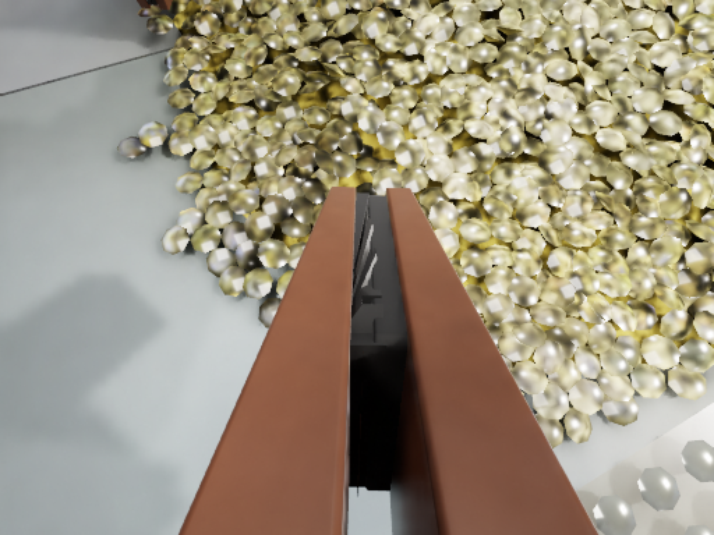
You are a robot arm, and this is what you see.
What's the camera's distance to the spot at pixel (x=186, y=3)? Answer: 19 centimeters
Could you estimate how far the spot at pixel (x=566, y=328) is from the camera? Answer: 14 centimeters
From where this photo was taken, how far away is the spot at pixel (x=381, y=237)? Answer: 5 centimeters
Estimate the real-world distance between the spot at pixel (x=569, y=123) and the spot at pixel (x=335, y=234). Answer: 15 centimeters
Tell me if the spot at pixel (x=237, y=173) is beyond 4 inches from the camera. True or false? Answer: True
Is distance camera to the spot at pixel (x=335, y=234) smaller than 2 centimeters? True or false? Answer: False
